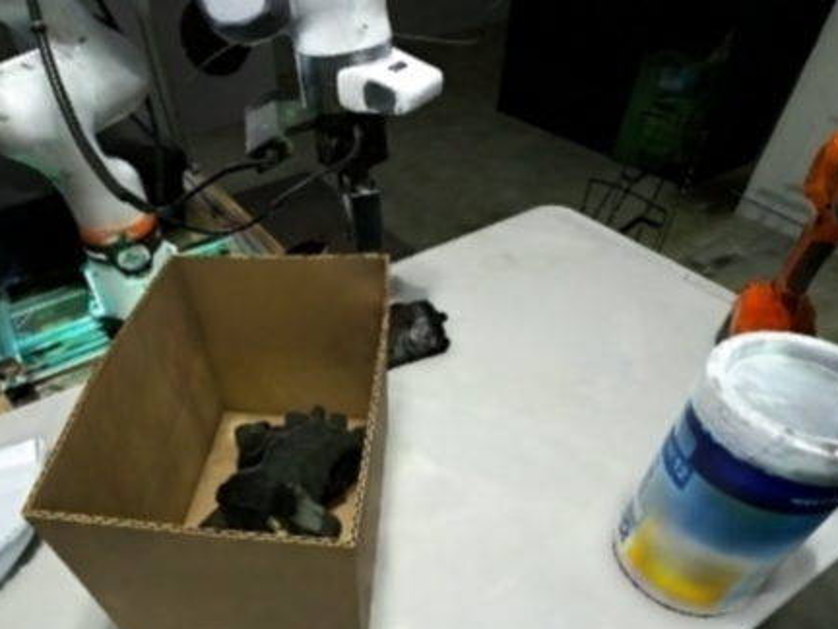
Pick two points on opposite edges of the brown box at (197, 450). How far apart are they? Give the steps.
True size ≈ 21.2 cm
Opposite edges: (58, 438), (383, 468)
Size in pixels = √((383 - 58)² + (468 - 438)²) = 326 px
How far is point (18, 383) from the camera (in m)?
0.860
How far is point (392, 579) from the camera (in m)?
0.492
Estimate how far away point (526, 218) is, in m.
0.909
